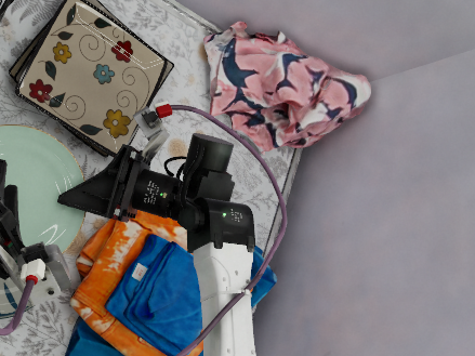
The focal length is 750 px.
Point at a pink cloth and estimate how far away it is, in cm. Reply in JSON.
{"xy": [253, 83], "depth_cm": 138.9}
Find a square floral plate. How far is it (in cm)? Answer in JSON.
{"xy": [67, 67], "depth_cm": 123.6}
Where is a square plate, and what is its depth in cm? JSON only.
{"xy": [28, 50], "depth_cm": 122.0}
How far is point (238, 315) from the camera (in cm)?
88.5
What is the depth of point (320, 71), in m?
1.405
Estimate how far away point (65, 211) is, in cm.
102.2
